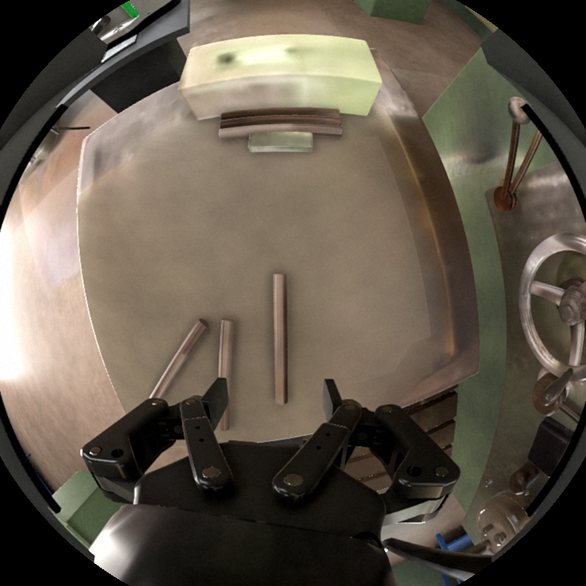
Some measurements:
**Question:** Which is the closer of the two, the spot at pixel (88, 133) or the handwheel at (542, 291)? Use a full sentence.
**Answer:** Weighing the spot at pixel (88, 133) against the handwheel at (542, 291) for camera distance, the nearer is the handwheel at (542, 291).

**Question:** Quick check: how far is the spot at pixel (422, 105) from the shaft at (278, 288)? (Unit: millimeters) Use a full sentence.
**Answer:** The spot at pixel (422, 105) and the shaft at (278, 288) are 1421 mm apart.

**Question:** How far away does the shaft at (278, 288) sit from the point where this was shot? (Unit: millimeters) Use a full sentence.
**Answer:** The shaft at (278, 288) appears at a camera distance of 197 mm.

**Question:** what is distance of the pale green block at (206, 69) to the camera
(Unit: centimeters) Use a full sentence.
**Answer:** In this image, the depth of the pale green block at (206, 69) is roughly 13.5 cm.

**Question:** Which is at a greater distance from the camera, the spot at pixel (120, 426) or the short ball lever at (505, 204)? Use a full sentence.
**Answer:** Between the spot at pixel (120, 426) and the short ball lever at (505, 204), the one lying at greater depth is the short ball lever at (505, 204).

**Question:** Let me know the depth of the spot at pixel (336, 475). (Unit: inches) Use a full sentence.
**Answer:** The distance from the camera to the spot at pixel (336, 475) is 2.4 in.

